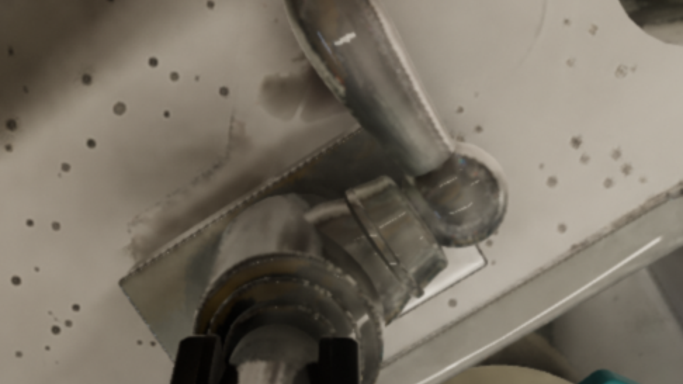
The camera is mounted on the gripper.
Question: Give me the range from the camera to the tap lever near (x=322, y=6).
[A] 44 mm [B] 127 mm [C] 217 mm [D] 74 mm
Answer: [B]

Question: Find the distance between pixel (x=90, y=154) and the camera.
[A] 376 mm [B] 740 mm [C] 192 mm [D] 98 mm
Answer: [C]

Question: How far is pixel (x=44, y=125) from where the picture was taken?
[A] 471 mm [B] 741 mm [C] 299 mm [D] 190 mm
Answer: [D]

